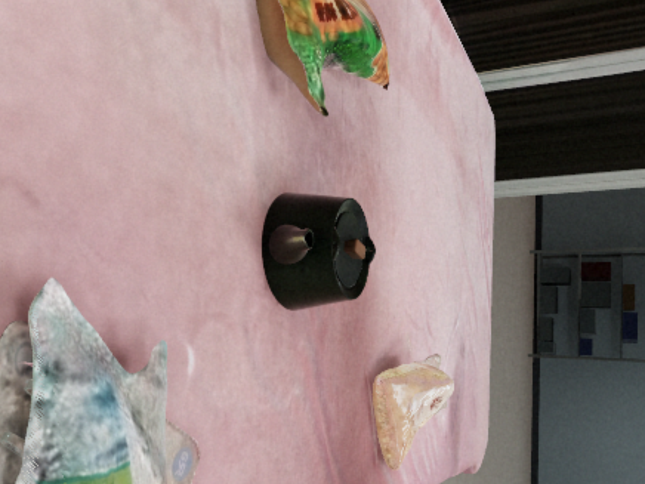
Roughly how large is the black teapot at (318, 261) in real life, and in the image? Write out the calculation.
Physical span ≈ 8.6 cm
Endpoints: (318, 195), (318, 306)
Span in pixels = 306 - 195 = 111 px
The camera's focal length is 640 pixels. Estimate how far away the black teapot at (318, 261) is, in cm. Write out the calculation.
Depth = focal length * physical span / span in pixels = 640 * 8.6 / 111 = 49.6 cm
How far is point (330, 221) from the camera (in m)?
0.47
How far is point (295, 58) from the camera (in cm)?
48.0
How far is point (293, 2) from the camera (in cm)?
47.2
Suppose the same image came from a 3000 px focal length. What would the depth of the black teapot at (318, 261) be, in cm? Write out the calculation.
Depth = focal length * physical span / span in pixels = 3000 * 8.6 / 111 = 232.4 cm
